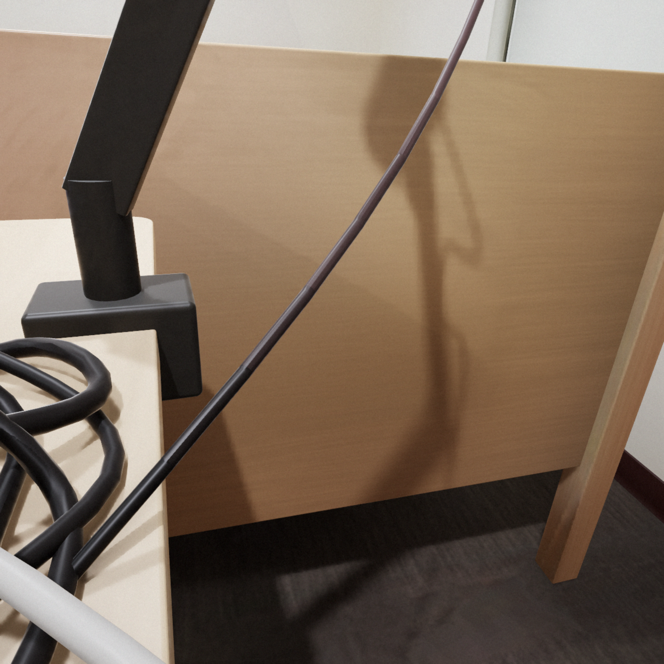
camera range to the spot at pixel (593, 286): 31.8 inches
camera range to the spot at pixel (375, 117): 23.9 inches
camera range to the spot at pixel (401, 136): 24.6 inches
camera range to the spot at pixel (22, 4): 87.0 inches
